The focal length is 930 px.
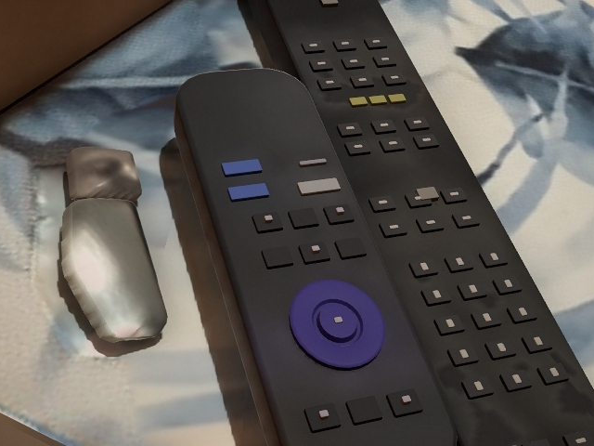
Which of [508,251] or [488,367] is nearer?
[488,367]

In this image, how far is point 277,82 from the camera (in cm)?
28.4

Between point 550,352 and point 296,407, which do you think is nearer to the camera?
point 296,407

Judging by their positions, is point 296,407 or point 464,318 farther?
point 464,318

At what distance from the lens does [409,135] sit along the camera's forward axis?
287 millimetres

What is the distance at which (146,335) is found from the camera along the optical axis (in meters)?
0.239

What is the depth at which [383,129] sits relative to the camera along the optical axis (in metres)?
0.285

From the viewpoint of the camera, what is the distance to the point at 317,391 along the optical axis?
21.5cm

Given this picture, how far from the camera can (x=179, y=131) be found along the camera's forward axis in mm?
272

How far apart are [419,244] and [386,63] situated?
7.6 cm

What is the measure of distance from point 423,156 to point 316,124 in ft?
0.113

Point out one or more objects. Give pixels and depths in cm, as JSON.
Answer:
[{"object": "short black remote control", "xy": [344, 373], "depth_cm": 21.9}]

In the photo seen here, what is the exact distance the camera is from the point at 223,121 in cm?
26.9

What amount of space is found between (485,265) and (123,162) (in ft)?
0.353

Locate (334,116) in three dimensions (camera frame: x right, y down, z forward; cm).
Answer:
(1.2, -3.3, 28.7)

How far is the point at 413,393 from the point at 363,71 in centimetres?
12.4

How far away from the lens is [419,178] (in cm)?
27.5

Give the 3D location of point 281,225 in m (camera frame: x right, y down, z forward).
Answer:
(-0.004, 0.001, 0.245)
